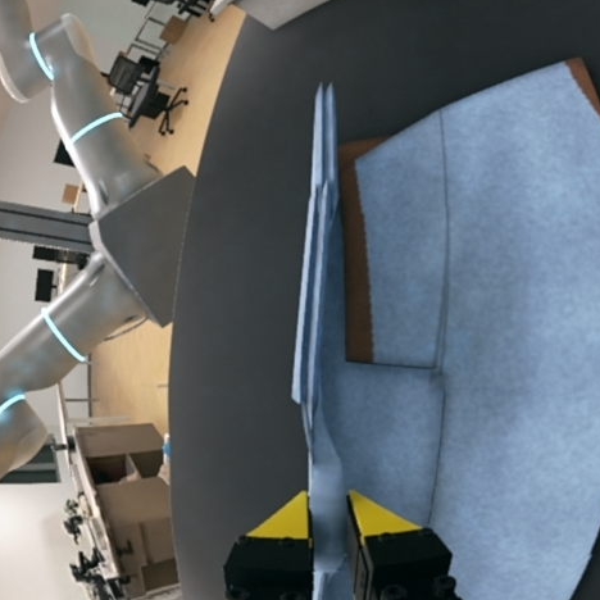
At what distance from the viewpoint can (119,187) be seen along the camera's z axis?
1.514 ft

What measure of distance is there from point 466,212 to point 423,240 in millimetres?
23

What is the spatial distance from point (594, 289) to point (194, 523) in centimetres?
40.3

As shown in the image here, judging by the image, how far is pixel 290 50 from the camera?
23.7 cm

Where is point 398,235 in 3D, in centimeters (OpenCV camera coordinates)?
(4.6, -3.0, 14.3)

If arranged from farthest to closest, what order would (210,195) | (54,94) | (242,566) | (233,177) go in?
1. (54,94)
2. (210,195)
3. (233,177)
4. (242,566)

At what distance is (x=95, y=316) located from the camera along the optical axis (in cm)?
47.3

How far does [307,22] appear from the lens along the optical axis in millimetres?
226

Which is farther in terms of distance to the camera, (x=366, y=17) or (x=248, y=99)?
(x=248, y=99)

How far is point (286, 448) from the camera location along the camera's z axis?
0.641 feet

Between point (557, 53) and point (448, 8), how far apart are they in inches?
3.30

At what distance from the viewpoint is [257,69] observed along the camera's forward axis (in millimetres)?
275

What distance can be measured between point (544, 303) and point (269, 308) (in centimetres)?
16.7

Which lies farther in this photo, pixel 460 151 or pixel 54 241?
pixel 54 241

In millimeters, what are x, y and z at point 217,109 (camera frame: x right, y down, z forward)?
(-100, -228, 326)

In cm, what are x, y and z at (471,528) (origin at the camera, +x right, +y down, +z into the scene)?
(7.4, 10.0, 9.9)

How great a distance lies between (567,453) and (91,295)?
0.604 metres

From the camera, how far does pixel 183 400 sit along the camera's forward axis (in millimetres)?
306

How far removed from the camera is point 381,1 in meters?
0.164

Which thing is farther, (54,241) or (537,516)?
(54,241)

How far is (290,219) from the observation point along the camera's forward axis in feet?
0.694

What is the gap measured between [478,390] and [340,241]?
105 millimetres

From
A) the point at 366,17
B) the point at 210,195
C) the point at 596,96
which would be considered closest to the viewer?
the point at 596,96
